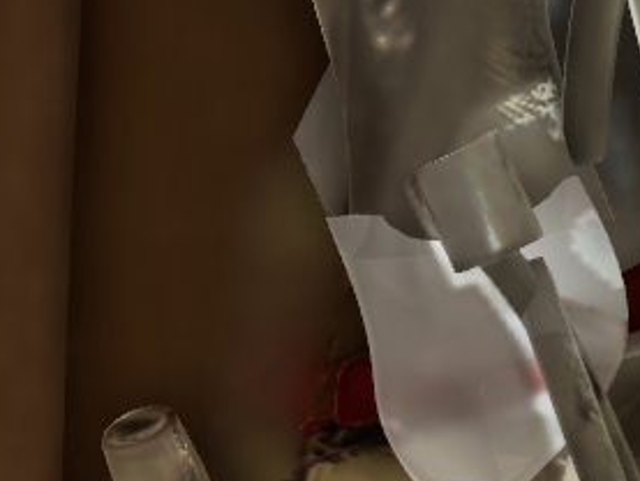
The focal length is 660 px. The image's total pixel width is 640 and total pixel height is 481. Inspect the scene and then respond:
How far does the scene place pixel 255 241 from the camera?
0.384 feet

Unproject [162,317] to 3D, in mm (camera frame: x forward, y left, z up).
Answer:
(123, 30, -14)

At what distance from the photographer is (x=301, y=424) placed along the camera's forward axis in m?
0.128

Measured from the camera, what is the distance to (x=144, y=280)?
121 millimetres

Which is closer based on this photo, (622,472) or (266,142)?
(622,472)

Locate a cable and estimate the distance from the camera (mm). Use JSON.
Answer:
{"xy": [583, 130], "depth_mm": 84}

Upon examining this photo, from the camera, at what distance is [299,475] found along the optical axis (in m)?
0.132

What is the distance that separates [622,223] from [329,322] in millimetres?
44

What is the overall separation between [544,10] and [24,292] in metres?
0.080

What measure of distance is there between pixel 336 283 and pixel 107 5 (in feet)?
0.190

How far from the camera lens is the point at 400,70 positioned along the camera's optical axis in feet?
0.273

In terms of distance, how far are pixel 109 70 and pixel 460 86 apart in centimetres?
5.7

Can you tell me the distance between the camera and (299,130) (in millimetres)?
107

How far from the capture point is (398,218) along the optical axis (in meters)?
0.087

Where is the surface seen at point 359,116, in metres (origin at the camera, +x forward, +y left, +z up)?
(0.086, -0.004, 0.014)

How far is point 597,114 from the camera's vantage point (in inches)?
3.26
